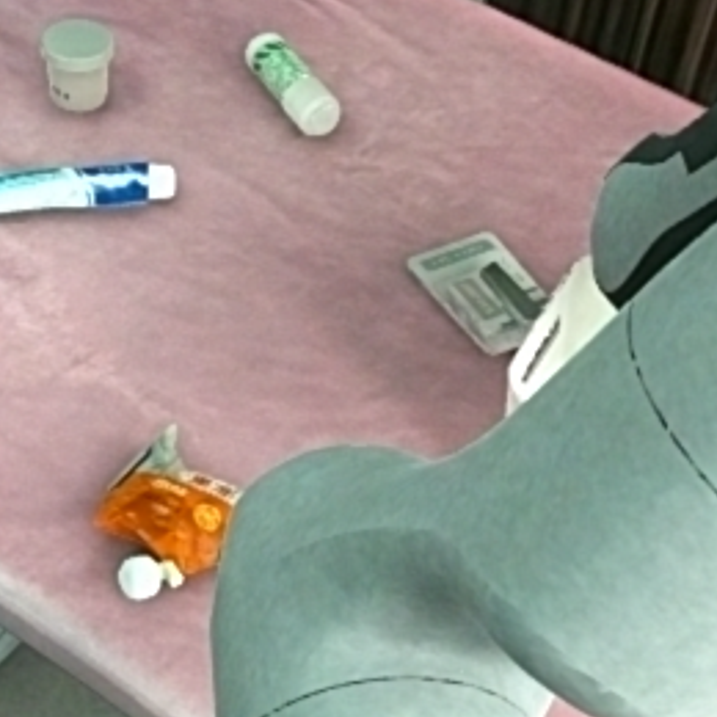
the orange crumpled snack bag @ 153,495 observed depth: 1.10 meters
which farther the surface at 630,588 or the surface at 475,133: the surface at 475,133
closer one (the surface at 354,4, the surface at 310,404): the surface at 310,404
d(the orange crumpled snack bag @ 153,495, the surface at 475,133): 0.49 meters
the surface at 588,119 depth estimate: 1.47 meters
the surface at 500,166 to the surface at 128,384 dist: 0.38 meters
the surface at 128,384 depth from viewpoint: 1.21 meters
